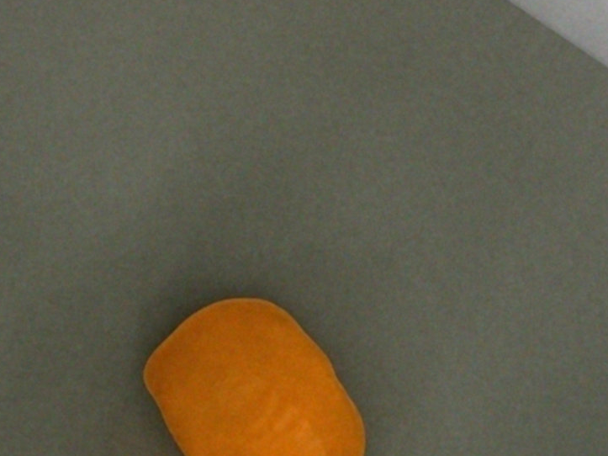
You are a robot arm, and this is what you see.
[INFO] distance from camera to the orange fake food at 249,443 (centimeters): 25
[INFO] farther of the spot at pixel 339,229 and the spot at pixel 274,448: spot at pixel 339,229
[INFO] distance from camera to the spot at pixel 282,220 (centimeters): 36
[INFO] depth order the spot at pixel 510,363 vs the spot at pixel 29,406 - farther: spot at pixel 510,363
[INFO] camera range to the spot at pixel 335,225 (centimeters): 36
